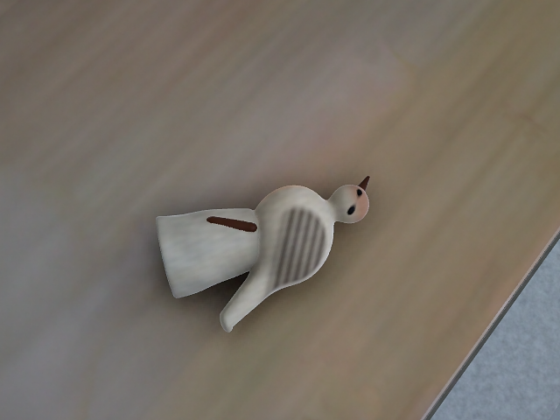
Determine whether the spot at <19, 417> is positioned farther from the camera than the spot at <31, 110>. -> no
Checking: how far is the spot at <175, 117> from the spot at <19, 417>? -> The distance is about 120 mm.
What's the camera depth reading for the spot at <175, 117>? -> Roughly 299 mm from the viewpoint.
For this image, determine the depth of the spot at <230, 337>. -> 266 mm from the camera.
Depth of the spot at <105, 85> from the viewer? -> I'd estimate 304 mm.
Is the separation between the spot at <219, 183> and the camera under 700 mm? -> yes
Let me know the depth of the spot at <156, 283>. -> Around 273 mm.
